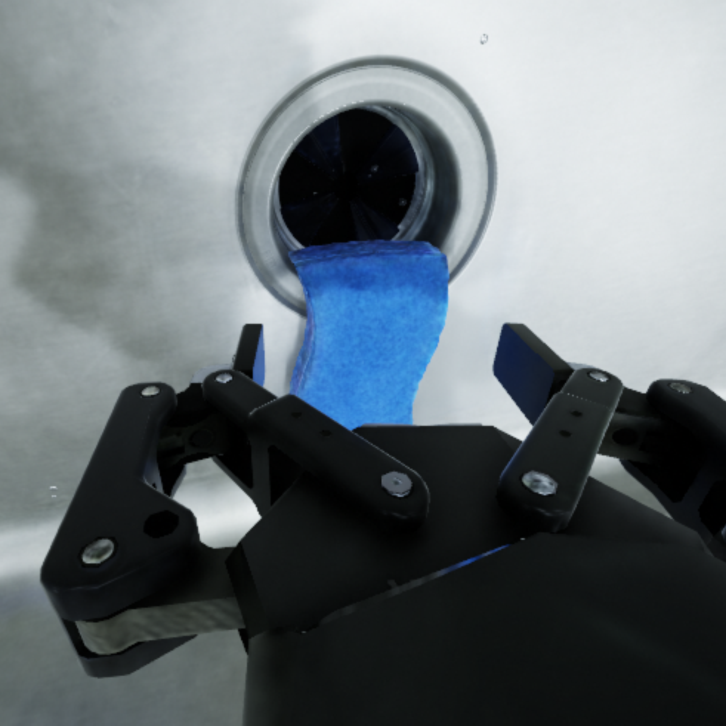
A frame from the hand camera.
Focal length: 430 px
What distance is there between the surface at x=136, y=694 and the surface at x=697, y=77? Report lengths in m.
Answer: 0.386 meters.
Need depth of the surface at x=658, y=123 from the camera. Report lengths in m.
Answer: 0.205 meters.
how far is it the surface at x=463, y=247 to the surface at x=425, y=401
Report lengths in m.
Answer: 0.093 meters.
